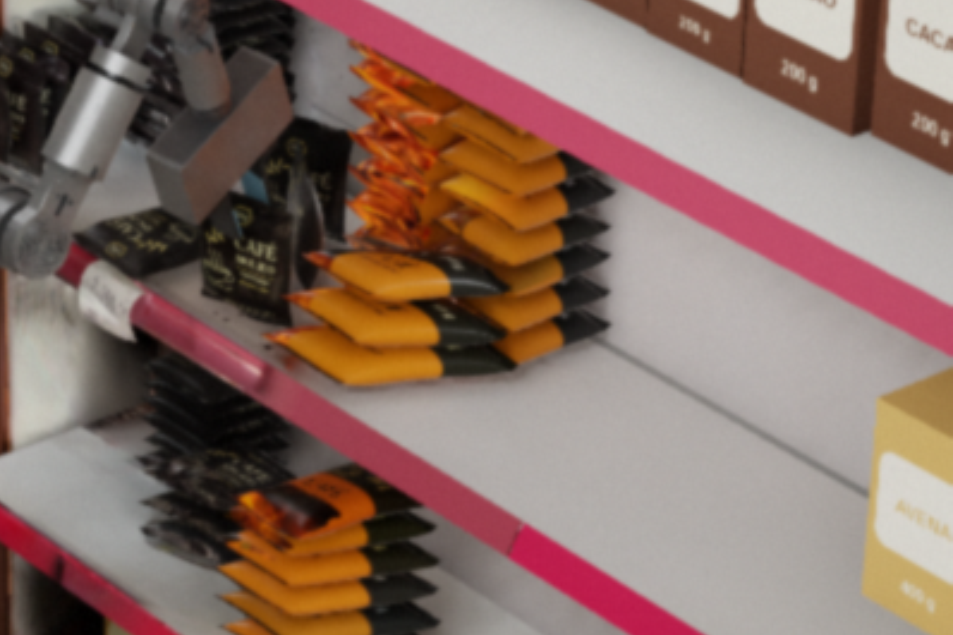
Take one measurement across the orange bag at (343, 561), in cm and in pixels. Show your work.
True span: about 19.4 cm
Opposite edges: (237, 555), (433, 567)
Span in pixels = sqrt((433 - 237)^2 + (567 - 555)^2) = 196 px
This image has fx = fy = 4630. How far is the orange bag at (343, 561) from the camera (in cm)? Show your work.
Depth = focal length * true span / span in pixels = 4630 * 19.4 / 196 = 458.3 cm
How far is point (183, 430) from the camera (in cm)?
490.4
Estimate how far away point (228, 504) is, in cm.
474.3
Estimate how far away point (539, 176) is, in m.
4.315
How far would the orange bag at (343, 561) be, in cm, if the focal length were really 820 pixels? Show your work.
Depth = focal length * true span / span in pixels = 820 * 19.4 / 196 = 81.2 cm
